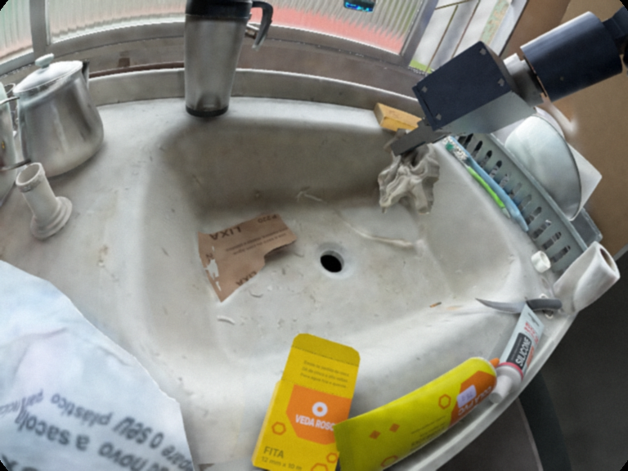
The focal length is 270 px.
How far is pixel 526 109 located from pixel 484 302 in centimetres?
20.7

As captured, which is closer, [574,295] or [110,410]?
[110,410]

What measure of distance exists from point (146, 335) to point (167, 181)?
0.649ft

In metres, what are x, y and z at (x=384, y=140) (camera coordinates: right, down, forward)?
(0.123, -0.165, 0.431)

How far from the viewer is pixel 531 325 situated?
21.7 cm

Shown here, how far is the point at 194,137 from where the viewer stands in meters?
0.310

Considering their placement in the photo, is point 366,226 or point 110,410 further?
point 366,226

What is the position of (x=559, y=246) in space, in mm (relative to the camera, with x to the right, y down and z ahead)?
(407, 18, 307)

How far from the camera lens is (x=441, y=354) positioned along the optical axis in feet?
0.625

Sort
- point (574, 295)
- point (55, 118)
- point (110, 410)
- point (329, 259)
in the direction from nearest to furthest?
point (110, 410)
point (55, 118)
point (574, 295)
point (329, 259)

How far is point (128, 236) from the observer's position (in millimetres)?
181

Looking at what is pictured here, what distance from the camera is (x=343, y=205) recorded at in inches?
17.66

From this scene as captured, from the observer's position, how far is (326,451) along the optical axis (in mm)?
111

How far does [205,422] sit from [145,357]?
5.8 centimetres

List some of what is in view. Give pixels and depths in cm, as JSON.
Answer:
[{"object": "brown sandpaper scrap", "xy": [231, 248], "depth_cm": 33.8}, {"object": "ribbed window", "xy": [130, 29], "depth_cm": 34.2}, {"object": "white drain fitting", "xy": [42, 207], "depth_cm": 13.8}, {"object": "small yellow box", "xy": [293, 429], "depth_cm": 11.5}, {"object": "large white bowl", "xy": [559, 162], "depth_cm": 28.9}, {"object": "crumpled grey rag", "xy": [416, 177], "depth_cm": 27.3}]

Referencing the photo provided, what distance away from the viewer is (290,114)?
371 millimetres

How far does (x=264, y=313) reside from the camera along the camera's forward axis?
0.299 metres

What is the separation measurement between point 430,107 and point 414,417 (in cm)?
21.7
